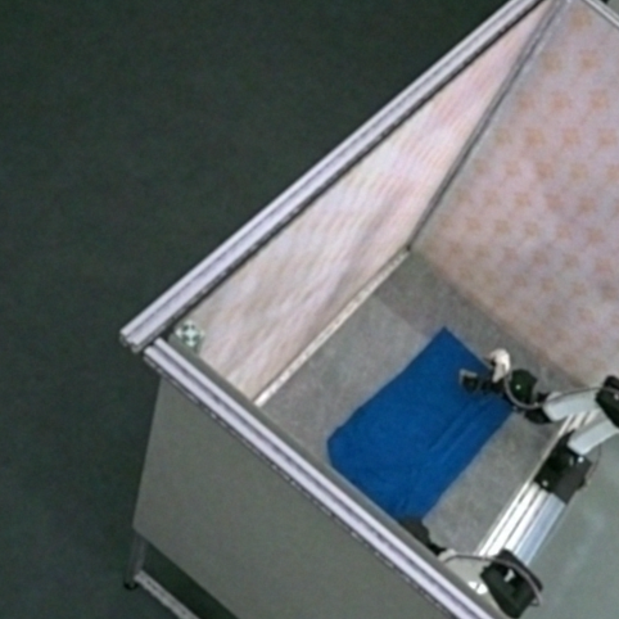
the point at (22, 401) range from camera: 272 cm.
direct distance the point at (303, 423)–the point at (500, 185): 85 cm.
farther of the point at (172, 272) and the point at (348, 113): The point at (348, 113).
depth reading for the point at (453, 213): 234 cm.
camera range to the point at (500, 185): 217 cm.
